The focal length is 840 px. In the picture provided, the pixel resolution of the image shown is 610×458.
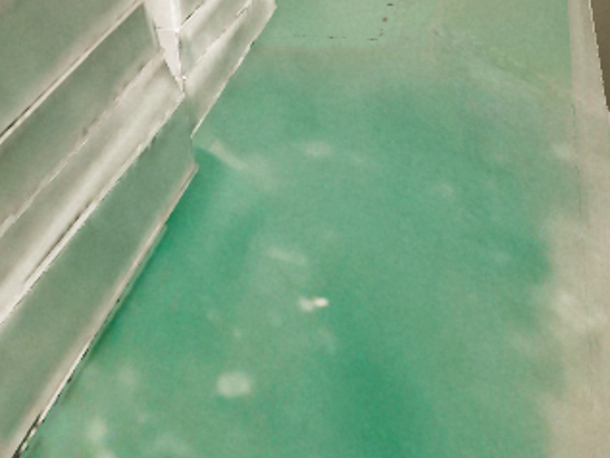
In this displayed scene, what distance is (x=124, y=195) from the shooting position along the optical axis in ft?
1.162

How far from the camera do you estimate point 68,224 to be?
0.309 m

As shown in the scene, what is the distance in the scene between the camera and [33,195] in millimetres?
282

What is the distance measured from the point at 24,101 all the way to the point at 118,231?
92 millimetres

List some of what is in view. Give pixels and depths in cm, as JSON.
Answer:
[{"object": "segmented metal block", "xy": [206, 81], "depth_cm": 49.0}]

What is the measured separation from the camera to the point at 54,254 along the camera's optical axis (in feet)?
0.978

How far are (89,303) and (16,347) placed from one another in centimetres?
5.3

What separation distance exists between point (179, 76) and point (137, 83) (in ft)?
0.291

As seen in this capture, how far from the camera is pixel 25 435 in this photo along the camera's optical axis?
284 mm

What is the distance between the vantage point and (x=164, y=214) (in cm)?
39.9

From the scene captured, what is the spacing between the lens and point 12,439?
276 millimetres

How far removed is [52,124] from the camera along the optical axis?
0.963 feet

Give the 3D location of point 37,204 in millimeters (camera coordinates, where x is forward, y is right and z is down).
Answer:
(288, -95, -9)

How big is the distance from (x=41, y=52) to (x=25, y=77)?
0.044 feet

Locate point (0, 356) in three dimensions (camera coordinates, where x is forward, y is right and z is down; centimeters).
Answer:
(26.8, -10.1, 4.3)
